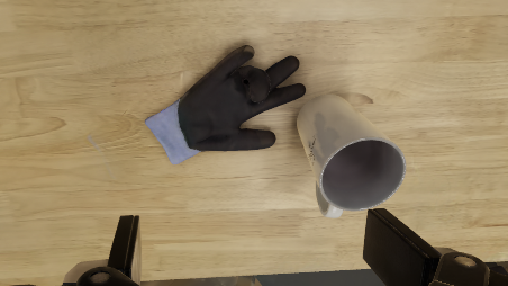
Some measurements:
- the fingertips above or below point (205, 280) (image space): above
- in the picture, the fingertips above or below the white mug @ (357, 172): below
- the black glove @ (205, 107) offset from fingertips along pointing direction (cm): 32
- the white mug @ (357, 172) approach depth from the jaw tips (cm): 27
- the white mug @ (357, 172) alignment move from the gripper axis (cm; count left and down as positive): (-17, 8)
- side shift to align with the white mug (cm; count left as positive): -17
